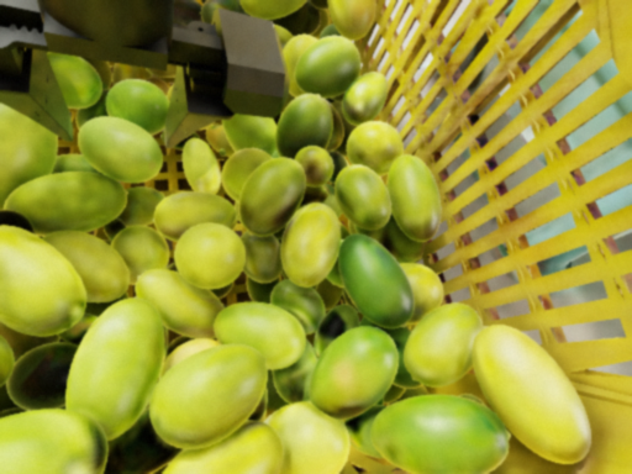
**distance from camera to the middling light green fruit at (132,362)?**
16.1 cm

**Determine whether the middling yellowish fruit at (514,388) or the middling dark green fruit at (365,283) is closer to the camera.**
the middling yellowish fruit

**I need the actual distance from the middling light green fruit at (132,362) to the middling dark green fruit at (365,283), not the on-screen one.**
12.6 cm

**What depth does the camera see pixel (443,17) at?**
21.8 cm

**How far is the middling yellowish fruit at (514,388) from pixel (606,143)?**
10.9 cm

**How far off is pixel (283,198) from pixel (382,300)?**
8.4 cm

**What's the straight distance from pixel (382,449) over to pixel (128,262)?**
19.6 cm

